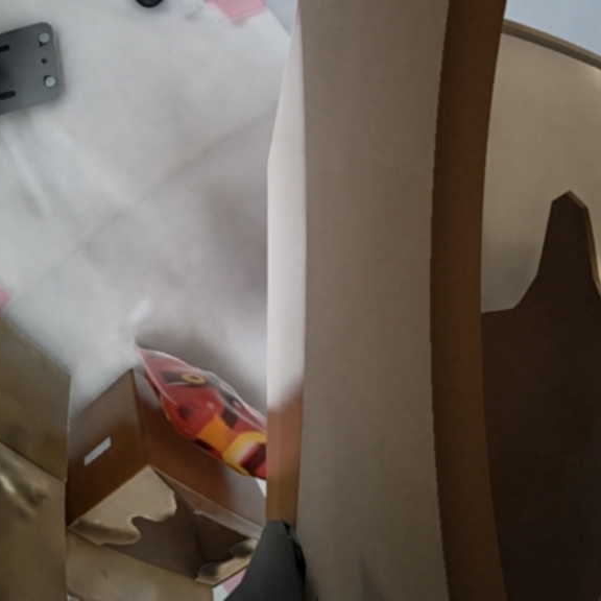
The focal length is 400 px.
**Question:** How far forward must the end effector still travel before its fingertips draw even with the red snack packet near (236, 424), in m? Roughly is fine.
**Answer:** 0.25

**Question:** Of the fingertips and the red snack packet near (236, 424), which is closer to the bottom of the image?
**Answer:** the fingertips

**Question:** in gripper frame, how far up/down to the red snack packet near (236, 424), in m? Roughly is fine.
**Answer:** down 0.07

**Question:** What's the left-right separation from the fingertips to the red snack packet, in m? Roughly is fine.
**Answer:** left 0.02

